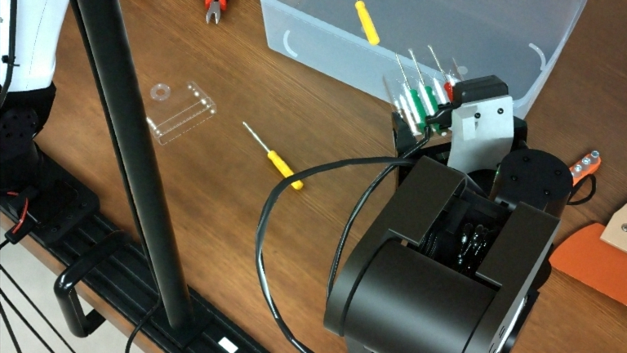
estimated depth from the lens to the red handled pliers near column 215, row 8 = 4.3 feet
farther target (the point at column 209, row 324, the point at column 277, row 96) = The point at column 277, row 96
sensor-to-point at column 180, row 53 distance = 4.2 feet
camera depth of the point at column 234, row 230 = 3.8 feet
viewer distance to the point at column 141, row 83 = 4.1 feet
